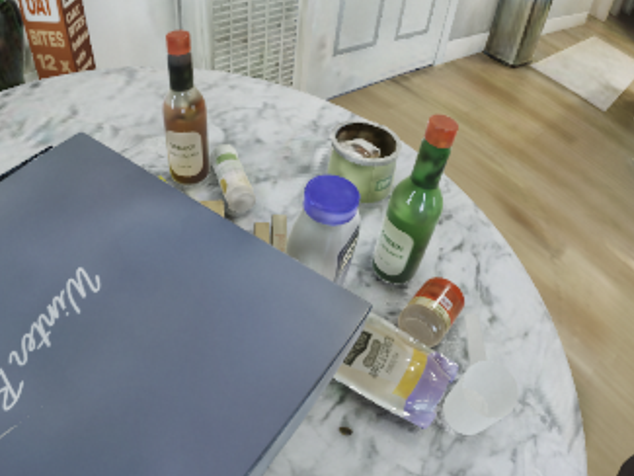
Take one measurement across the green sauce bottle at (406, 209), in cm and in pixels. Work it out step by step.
True size ≈ 4.6 cm
Opposite edges: (388, 202), (437, 222)
Apparent size = √((437 − 388)² + (222 − 202)²) = 53 px
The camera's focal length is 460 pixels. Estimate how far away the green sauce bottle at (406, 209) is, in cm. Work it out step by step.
Distance from the camera = focal length × true size ÷ apparent size = 460 × 4.6 ÷ 53 = 39.9 cm
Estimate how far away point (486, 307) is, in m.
0.44
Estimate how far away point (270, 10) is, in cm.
131.1
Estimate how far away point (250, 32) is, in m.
1.32
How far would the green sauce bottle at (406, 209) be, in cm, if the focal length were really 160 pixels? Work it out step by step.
Distance from the camera = focal length × true size ÷ apparent size = 160 × 4.6 ÷ 53 = 13.9 cm
